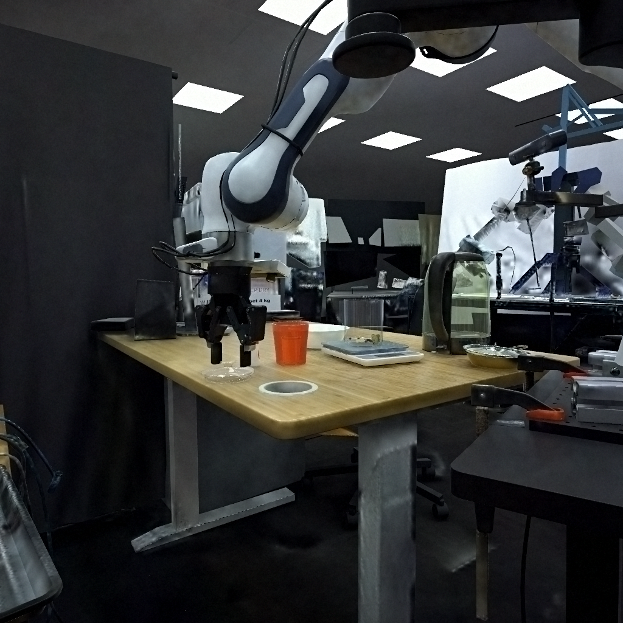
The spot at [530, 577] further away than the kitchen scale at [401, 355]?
Yes
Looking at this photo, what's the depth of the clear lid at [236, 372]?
Estimated at 77 cm.
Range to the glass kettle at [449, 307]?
Close to 101 cm.
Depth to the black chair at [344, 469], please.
The black chair at [344, 469] sits about 195 cm away.
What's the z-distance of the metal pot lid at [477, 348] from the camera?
Roughly 91 cm.
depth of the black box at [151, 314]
Looks like 130 cm.
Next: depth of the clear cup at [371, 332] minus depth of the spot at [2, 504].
Looks like 46 cm.
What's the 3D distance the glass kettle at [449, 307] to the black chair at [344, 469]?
~117 cm
